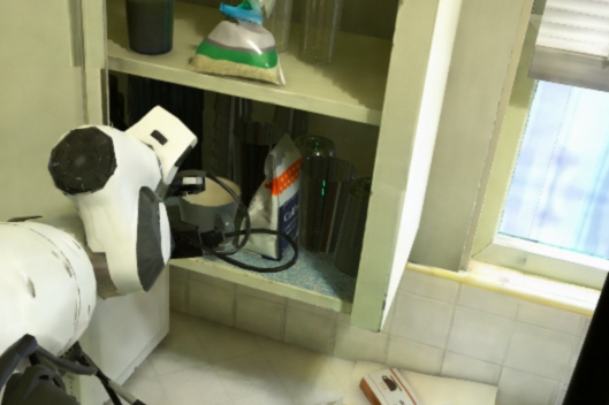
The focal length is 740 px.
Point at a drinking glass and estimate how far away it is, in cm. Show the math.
Pixel: (319, 29)
Edge pixels: (301, 15), (340, 17)
Span in the image = sqrt((340 - 301)^2 + (17 - 15)^2) = 39 px
Actual span ≈ 5.5 cm
Depth = focal length * actual span / span in the image = 740 * 5.5 / 39 = 104.4 cm
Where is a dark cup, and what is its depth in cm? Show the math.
Pixel: (153, 23)
Edge pixels: (125, 12), (173, 12)
Span in the image = 173 - 125 = 48 px
Actual span ≈ 6.5 cm
Depth = focal length * actual span / span in the image = 740 * 6.5 / 48 = 100.2 cm
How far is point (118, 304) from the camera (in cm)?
126.8
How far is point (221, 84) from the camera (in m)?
0.99
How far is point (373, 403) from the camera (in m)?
1.40
